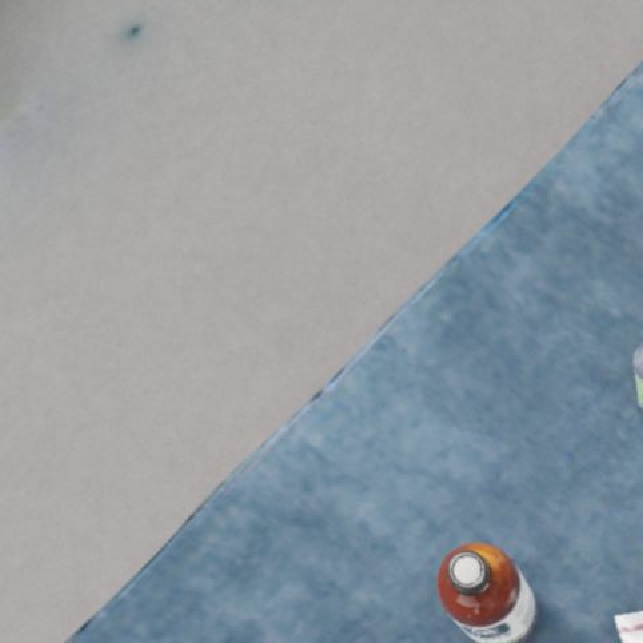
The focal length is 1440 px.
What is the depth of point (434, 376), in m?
1.360
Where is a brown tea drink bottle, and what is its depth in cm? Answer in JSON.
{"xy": [495, 624], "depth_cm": 112.8}
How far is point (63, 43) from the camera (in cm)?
250.6
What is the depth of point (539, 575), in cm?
127.4
